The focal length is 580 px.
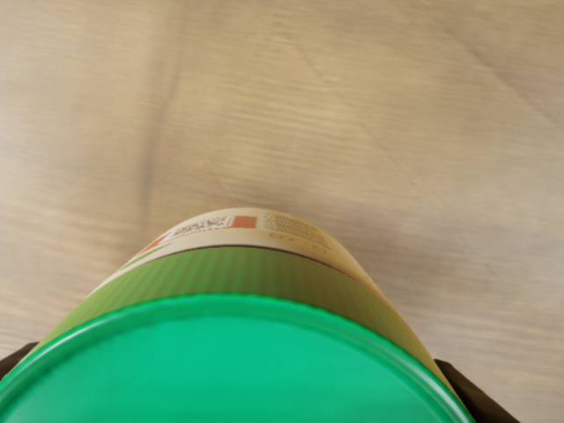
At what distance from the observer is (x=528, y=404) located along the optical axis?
188 mm

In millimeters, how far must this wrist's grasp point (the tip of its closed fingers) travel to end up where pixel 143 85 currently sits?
100

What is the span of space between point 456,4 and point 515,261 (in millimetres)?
80

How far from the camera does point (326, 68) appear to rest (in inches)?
6.75

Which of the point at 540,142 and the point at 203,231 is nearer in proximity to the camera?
the point at 203,231

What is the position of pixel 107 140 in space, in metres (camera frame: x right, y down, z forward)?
(-0.052, -0.021, 0.171)

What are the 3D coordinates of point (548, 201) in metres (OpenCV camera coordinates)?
(0.083, -0.003, 0.180)

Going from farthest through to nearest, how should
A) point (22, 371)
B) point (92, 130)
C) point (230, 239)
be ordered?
point (92, 130)
point (230, 239)
point (22, 371)

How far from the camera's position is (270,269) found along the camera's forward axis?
72 mm

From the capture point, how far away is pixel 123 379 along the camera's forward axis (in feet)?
0.200

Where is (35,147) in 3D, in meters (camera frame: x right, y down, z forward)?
(-0.073, -0.019, 0.170)

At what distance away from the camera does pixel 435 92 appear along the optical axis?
6.85 inches

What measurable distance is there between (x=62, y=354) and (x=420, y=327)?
142mm

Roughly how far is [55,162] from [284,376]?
133mm

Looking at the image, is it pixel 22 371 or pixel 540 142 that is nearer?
pixel 22 371

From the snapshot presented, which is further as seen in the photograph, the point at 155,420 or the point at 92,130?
the point at 92,130

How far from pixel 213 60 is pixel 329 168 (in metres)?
0.047

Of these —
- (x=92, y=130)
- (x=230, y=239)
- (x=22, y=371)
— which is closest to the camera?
(x=22, y=371)

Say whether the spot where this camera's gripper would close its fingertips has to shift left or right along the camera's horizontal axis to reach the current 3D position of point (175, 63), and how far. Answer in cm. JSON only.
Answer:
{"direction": "left", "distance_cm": 2.4}

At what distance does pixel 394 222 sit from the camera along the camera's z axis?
17.8 centimetres

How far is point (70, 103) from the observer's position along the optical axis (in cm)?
16.9

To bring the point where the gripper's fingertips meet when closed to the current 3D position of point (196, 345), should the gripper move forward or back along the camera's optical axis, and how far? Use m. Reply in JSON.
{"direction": "back", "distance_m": 0.044}

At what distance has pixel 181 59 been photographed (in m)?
0.169

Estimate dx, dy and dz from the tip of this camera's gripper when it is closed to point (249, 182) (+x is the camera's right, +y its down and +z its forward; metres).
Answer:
(-0.002, -0.040, 0.070)

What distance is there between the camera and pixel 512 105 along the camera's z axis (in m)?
0.176

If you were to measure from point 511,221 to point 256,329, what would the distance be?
14.1 cm
